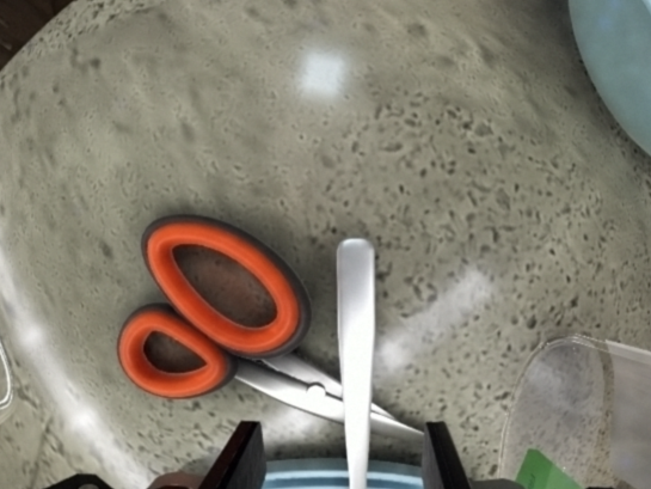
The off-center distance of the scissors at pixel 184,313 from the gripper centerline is 5.3 cm left.
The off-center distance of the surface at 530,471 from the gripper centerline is 6.8 cm right.
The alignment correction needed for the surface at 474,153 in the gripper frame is 5.1 cm right and 9.6 cm up.
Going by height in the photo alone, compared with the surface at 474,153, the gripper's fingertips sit lower.
